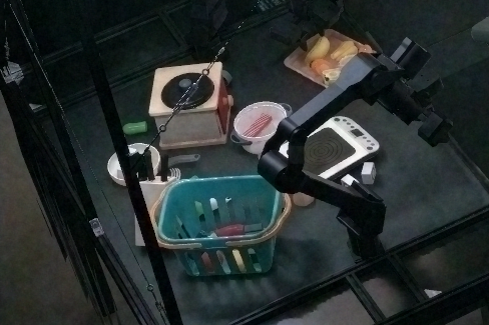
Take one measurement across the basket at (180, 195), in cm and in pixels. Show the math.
Real span ≈ 19.9 cm
Edges: (218, 177), (223, 274)
Span in pixels = √((223 - 218)² + (274 - 177)²) = 97 px
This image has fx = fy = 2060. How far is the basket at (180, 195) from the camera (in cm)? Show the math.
Depth = focal length × real span / span in pixels = 2060 × 19.9 / 97 = 422.6 cm
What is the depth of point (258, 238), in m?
4.022
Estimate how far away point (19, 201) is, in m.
5.559
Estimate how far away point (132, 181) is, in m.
3.493
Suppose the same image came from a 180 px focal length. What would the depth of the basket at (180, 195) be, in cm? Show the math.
Depth = focal length × real span / span in pixels = 180 × 19.9 / 97 = 36.9 cm
